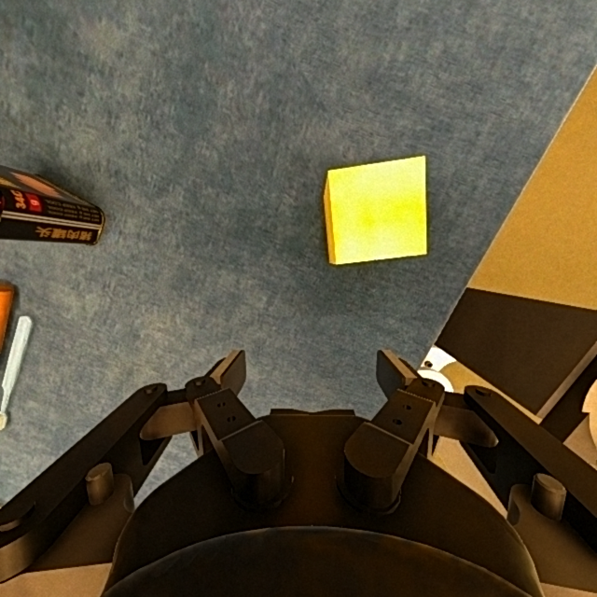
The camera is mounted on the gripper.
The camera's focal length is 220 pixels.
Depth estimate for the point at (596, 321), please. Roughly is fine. around 25 centimeters
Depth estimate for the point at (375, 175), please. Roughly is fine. around 16 centimeters
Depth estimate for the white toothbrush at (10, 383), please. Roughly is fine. around 29 centimeters
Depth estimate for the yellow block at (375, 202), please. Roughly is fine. around 16 centimeters
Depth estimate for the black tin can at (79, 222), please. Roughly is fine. around 23 centimeters
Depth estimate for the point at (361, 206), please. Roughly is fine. around 16 centimeters
